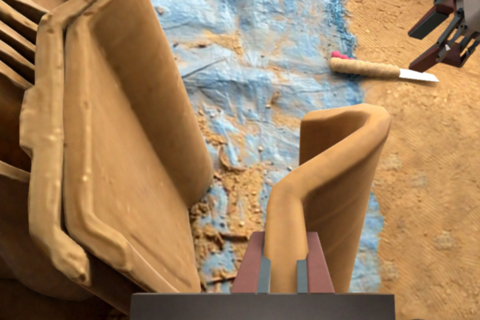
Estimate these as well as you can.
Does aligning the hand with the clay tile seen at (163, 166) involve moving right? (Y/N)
N
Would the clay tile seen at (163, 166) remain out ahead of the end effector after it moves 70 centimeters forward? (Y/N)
N
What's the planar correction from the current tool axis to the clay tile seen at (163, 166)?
12.0 centimeters to the left, 5.2 centimeters down
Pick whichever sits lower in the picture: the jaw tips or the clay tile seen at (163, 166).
the jaw tips
